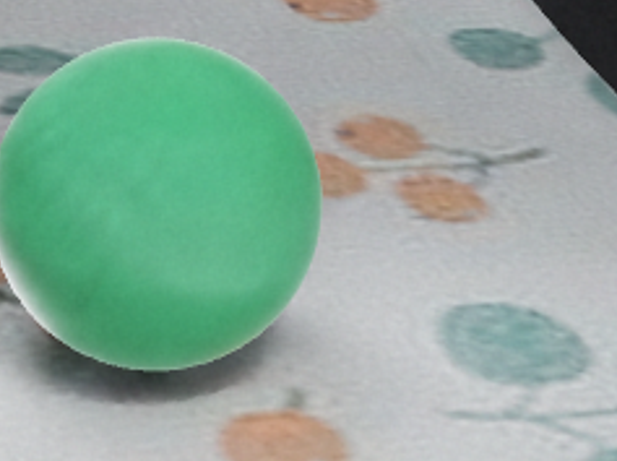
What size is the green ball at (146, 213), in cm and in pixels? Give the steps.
True size: about 6.0 cm
Opposite edges: (39, 321), (273, 87)
Apparent size = sqrt((273 - 39)^2 + (321 - 87)^2) = 331 px
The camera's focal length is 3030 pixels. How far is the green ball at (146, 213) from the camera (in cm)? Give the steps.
Distance = focal length * true size / apparent size = 3030 * 6.0 / 331 = 54.9 cm
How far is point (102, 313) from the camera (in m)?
0.54
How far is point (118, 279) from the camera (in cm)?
53.8
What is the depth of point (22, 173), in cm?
54.7
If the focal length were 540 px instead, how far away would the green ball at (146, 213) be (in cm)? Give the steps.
Distance = focal length * true size / apparent size = 540 * 6.0 / 331 = 9.8 cm
